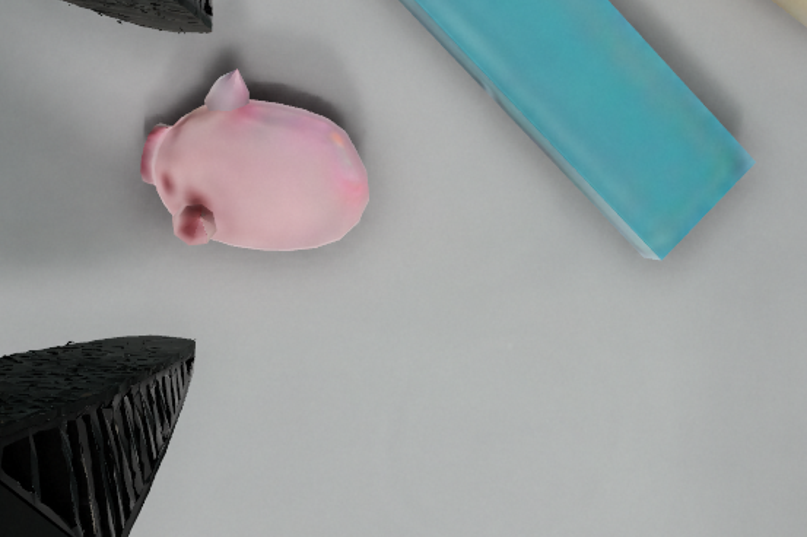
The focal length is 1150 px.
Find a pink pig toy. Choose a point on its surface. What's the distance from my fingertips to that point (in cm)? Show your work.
Where the fingertips would meet: at (186, 186), depth ≈ 20.0 cm
Pink pig toy: at (321, 183), depth ≈ 23.2 cm
Ahead = object depth - fingertip depth = 23.2 - 20.0 = 3.2 cm
Right of the fingertips ≈ 1.6 cm
Down from the fingertips ≈ -0.4 cm
Total distance = sqrt(ahead^2 + right^2 + down^2) = sqrt(3.2^2 + 1.6^2 + (-0.4)^2) = 3.6 cm
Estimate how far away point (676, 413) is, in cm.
28.5
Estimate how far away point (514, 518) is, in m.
0.276
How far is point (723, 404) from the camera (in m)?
0.288
